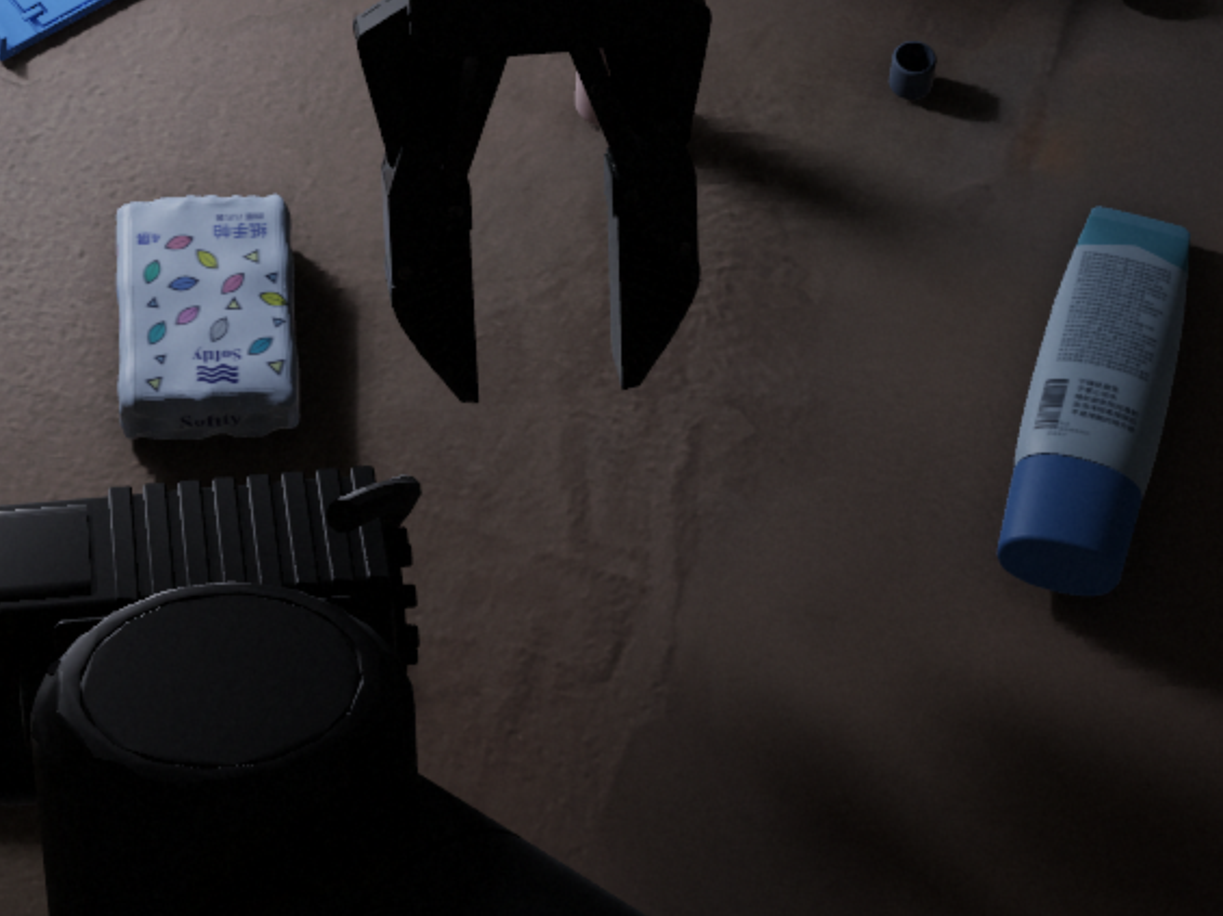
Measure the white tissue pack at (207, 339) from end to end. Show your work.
Actual size ≈ 8.3 cm
Opposite edges: (207, 197), (207, 437)
Apparent size = 437 - 197 = 240 px
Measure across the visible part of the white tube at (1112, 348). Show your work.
Actual size ≈ 4.3 cm
Opposite edges: (1045, 332), (1175, 364)
Apparent size = √((1175 - 1045)² + (364 - 332)²) = 134 px
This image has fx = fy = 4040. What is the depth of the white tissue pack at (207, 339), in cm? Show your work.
Distance = focal length · actual size / apparent size = 4040 · 8.3 / 240 = 139.7 cm
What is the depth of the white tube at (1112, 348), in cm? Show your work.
Distance = focal length · actual size / apparent size = 4040 · 4.3 / 134 = 129.6 cm
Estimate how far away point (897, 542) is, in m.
1.29
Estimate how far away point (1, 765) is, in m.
0.93
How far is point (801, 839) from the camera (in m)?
1.23
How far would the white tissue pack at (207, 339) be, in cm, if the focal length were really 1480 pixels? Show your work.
Distance = focal length · actual size / apparent size = 1480 · 8.3 / 240 = 51.2 cm
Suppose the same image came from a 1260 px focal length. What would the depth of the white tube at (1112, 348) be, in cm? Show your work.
Distance = focal length · actual size / apparent size = 1260 · 4.3 / 134 = 40.4 cm
